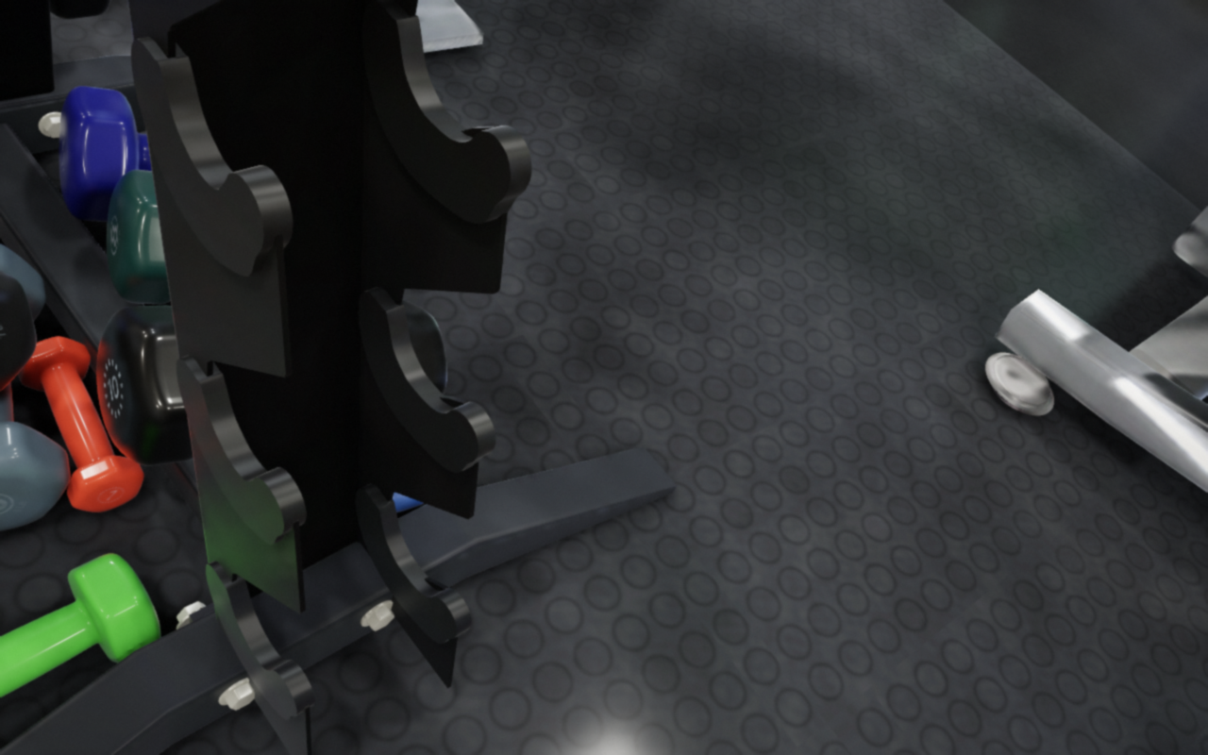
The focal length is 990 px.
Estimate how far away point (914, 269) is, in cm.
104.3
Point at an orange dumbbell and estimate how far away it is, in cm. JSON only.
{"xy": [98, 464], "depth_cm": 60.8}
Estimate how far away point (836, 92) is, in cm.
122.5
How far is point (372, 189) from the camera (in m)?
0.444
